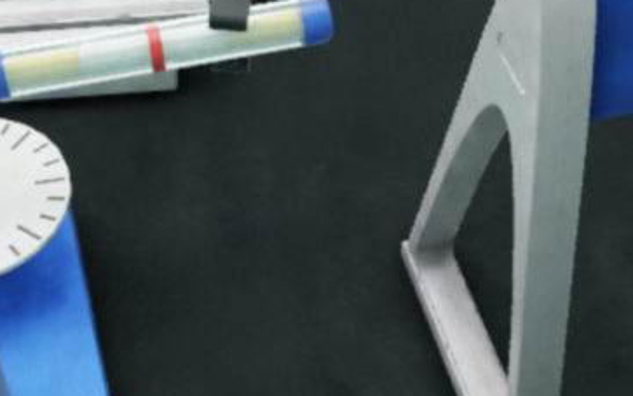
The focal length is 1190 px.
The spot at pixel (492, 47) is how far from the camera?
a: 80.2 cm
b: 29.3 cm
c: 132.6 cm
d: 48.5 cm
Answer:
d
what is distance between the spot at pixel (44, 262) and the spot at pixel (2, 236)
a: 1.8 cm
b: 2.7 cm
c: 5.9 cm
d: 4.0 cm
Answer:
c
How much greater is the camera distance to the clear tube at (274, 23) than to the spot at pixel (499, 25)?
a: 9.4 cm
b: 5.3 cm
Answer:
a
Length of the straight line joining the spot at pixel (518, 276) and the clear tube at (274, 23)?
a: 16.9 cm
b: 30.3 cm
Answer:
a
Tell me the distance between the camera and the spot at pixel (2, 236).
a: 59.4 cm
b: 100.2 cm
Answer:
a
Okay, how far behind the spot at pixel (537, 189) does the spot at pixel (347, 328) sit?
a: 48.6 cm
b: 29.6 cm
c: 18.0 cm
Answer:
c
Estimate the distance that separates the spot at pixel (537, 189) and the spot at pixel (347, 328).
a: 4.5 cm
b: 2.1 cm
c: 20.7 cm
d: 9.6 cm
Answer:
c
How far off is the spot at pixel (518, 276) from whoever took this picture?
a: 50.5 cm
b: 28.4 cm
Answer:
a
